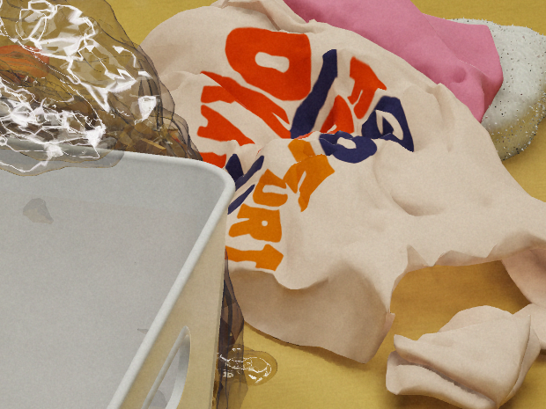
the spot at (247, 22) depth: 2.18 m
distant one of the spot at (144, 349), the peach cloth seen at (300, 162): The peach cloth seen at (300, 162)
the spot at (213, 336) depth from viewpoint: 1.84 m
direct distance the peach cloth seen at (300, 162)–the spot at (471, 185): 0.09 m
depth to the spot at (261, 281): 2.05 m
